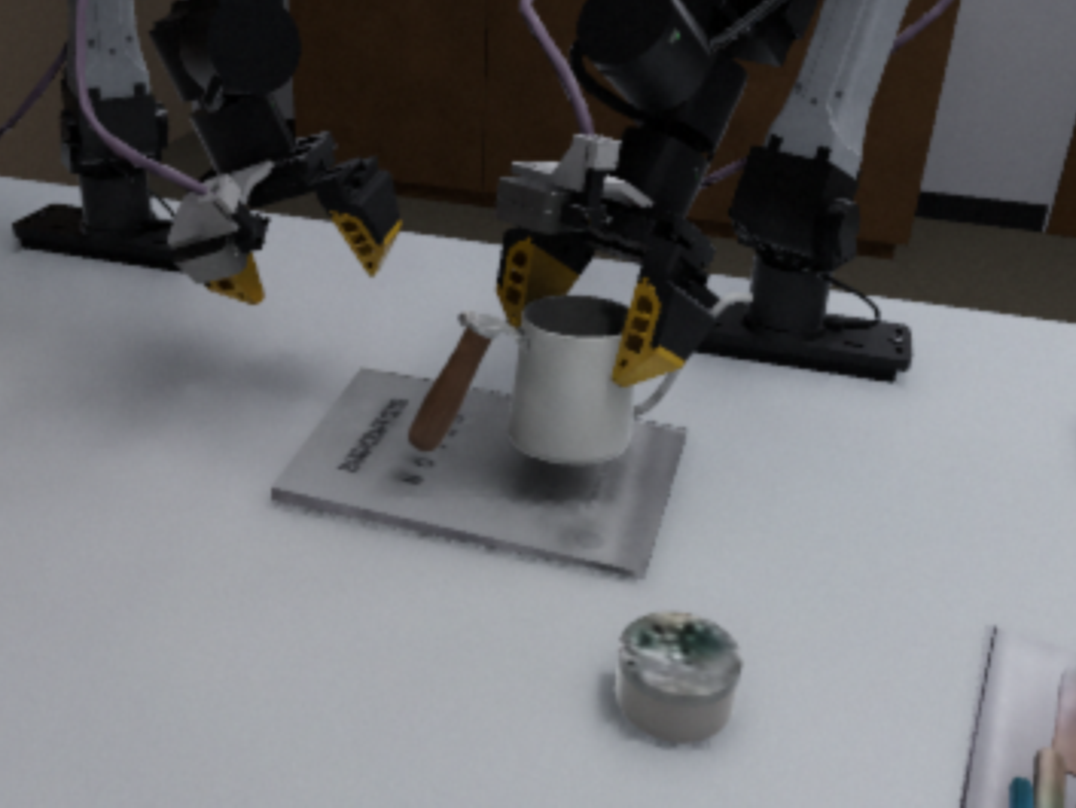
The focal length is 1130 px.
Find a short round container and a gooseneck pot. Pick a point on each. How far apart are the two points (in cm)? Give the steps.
Short round container: pixel (635, 711), depth ≈ 55.1 cm
Gooseneck pot: pixel (556, 355), depth ≈ 66.0 cm
Offset across the image ≈ 17.8 cm
Depth offset = 66.0 − 55.1 = 10.9 cm
Straight-line distance = √(offset across the image² + depth offset²) = √(17.8² + 10.9²) = 20.9 cm
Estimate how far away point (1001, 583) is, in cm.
66.6
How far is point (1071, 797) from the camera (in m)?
0.524
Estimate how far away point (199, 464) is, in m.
0.758
